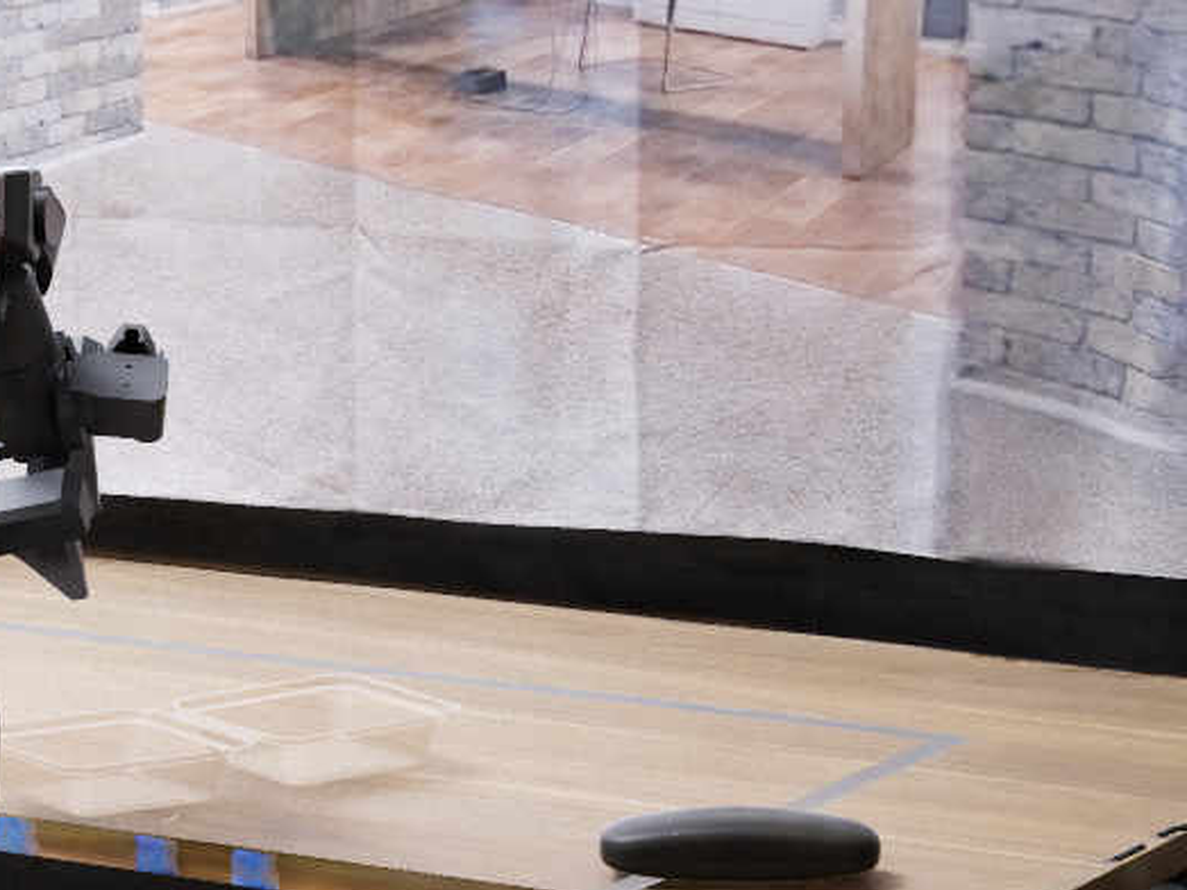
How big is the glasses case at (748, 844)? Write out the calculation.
True size: about 16.3 cm
Edge pixels: (599, 844), (880, 844)
Size in the image = 880 - 599 = 281 px
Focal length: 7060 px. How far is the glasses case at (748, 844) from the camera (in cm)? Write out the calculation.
Depth = focal length * true size / size in the image = 7060 * 16.3 / 281 = 409.5 cm
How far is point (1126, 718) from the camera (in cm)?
455.9
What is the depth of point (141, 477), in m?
5.013
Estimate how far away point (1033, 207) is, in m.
4.651
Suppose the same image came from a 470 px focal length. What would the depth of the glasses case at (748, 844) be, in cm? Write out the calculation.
Depth = focal length * true size / size in the image = 470 * 16.3 / 281 = 27.3 cm
